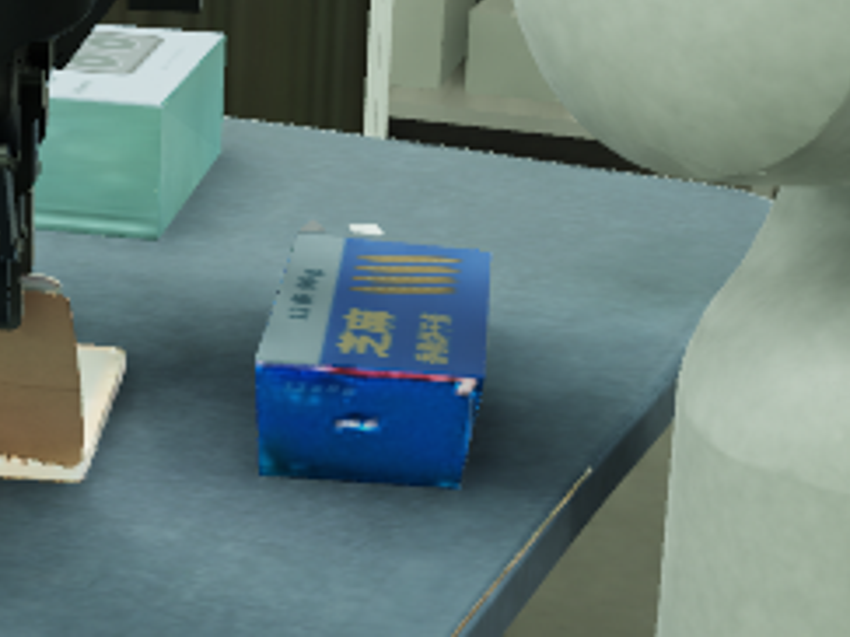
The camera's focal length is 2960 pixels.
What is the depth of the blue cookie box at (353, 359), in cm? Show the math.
Real span ≈ 9.4 cm
Edge pixels: (258, 353), (485, 369)
Apparent span = sqrt((485 - 258)^2 + (369 - 353)^2) = 228 px
Distance from the camera = focal length * real span / apparent span = 2960 * 9.4 / 228 = 122.0 cm
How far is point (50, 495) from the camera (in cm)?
121.7
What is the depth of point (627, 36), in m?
0.600
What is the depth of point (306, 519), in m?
1.198
